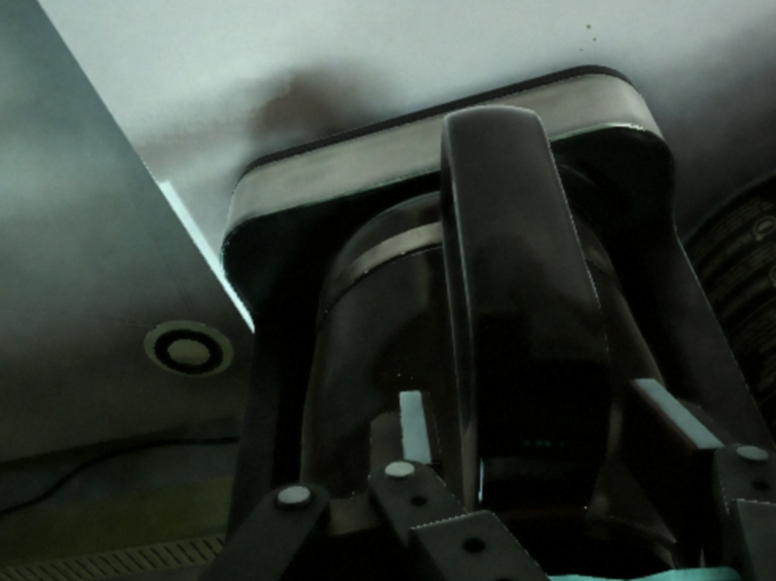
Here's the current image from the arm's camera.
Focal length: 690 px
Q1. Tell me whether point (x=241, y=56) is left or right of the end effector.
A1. left

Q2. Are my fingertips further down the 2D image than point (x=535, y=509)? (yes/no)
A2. no

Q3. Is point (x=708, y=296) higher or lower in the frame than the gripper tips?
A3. higher

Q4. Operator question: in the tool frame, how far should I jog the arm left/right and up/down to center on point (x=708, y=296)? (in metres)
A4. 0.129 meters right and 0.018 meters down

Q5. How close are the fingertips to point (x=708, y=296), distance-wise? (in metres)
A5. about 0.222 meters

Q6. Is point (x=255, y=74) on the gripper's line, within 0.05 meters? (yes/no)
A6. no

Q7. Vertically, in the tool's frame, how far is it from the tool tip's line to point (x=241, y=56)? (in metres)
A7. 0.093 meters up

